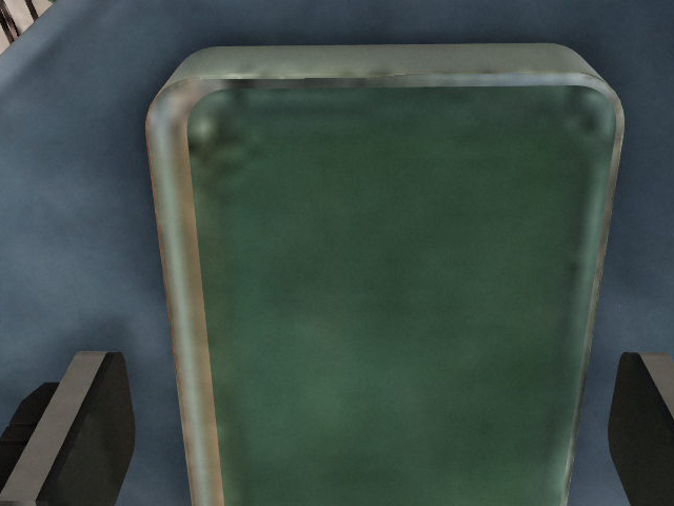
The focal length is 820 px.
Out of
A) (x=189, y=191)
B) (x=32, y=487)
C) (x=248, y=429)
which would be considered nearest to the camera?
(x=32, y=487)

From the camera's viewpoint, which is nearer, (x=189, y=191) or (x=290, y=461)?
(x=189, y=191)

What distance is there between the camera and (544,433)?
0.496 feet

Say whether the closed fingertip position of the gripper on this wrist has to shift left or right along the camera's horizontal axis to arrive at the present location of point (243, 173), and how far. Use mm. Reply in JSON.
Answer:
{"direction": "left", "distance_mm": 21}

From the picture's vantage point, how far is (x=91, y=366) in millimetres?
134

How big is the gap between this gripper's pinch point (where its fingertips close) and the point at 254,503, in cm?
3.7

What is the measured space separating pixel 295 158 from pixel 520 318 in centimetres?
4.8

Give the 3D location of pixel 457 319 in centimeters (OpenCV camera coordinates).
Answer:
(2.1, 1.1, 14.0)

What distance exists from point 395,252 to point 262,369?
1.29 inches

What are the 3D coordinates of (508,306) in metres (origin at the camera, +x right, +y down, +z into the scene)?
(0.029, 0.009, 0.139)

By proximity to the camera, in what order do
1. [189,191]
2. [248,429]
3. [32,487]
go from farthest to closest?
[248,429] > [189,191] > [32,487]

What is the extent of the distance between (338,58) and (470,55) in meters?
0.02

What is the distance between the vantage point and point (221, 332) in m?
0.14

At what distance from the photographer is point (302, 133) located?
0.12m

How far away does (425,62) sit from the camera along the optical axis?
4.99 inches

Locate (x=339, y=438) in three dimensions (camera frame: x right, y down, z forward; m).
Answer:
(0.001, 0.034, 0.153)

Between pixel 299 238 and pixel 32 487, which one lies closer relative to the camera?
pixel 32 487

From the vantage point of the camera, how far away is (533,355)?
0.14 m

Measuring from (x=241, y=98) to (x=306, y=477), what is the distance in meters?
0.07

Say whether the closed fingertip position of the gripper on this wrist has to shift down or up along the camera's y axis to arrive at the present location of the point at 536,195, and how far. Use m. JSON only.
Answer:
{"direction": "up", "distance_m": 0.031}

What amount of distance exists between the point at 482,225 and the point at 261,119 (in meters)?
0.04

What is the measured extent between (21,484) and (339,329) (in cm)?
5.6

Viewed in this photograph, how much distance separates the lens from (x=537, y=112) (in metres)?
0.12

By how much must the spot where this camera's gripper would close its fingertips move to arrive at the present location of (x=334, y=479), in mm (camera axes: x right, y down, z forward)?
(-7, 21, 8)

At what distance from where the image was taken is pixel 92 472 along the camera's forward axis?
0.12m

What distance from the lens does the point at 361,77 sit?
0.399 ft
